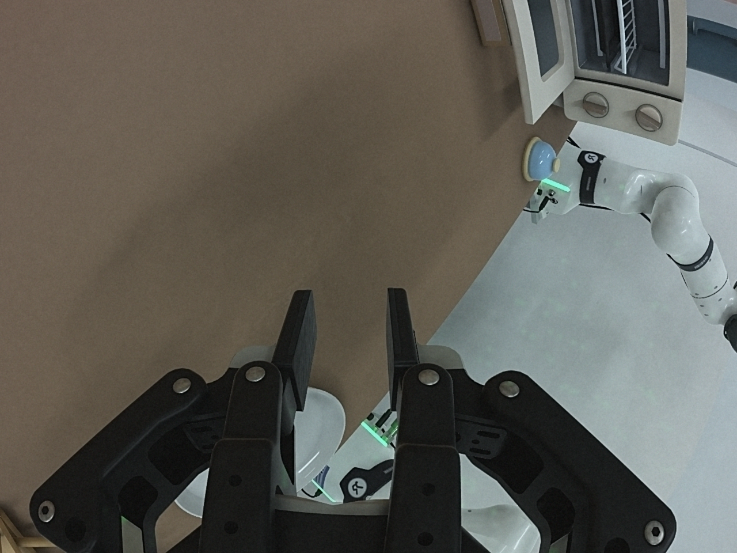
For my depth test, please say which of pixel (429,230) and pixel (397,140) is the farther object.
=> Pixel (429,230).
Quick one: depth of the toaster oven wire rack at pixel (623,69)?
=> 0.270 meters.
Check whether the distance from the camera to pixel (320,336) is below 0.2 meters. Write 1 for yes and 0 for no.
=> 0
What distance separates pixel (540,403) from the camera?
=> 0.063 meters.
